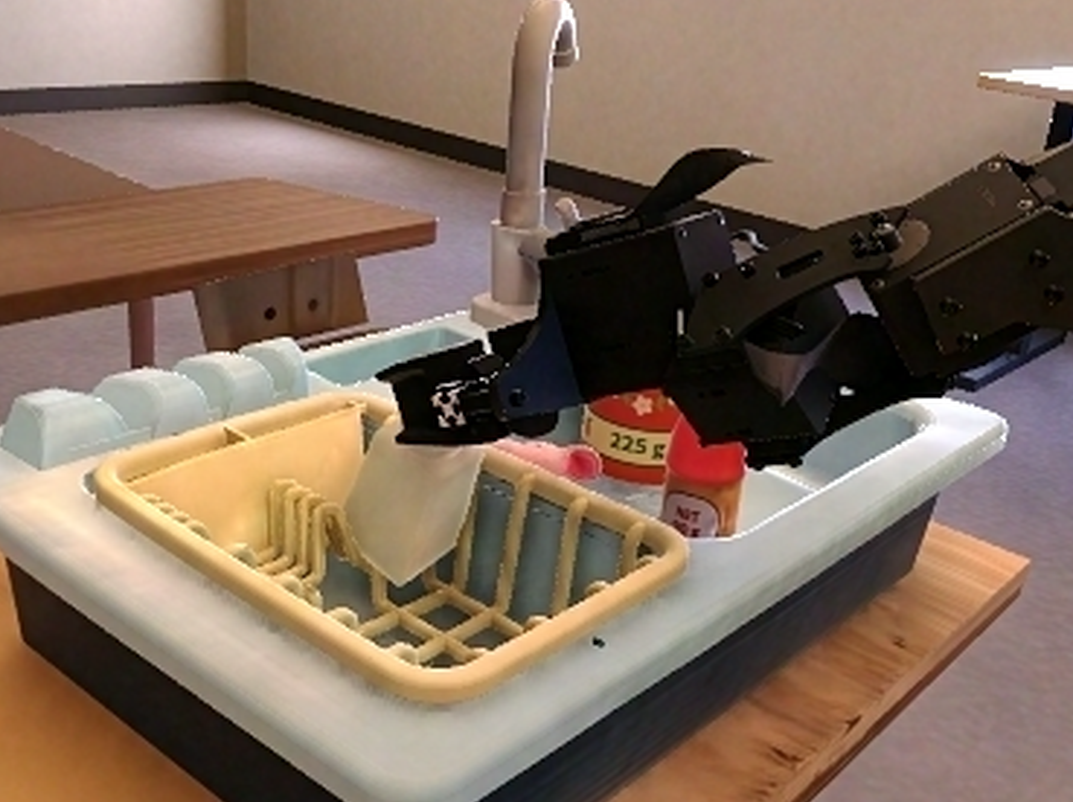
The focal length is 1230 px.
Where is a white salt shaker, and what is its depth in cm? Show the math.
Pixel: (394, 524)
Endpoints: (352, 486), (461, 522)
Size in pixels = sqrt((461 - 352)^2 + (522 - 486)^2) = 115 px
Real size: about 4.4 cm
Distance = focal length * real size / size in pixels = 1230 * 4.4 / 115 = 47.1 cm
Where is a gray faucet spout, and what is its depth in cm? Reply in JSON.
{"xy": [533, 59], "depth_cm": 59.1}
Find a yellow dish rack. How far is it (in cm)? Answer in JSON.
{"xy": [173, 483], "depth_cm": 43.6}
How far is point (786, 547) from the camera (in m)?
0.44
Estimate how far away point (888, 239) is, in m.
0.31
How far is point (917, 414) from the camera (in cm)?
59.2
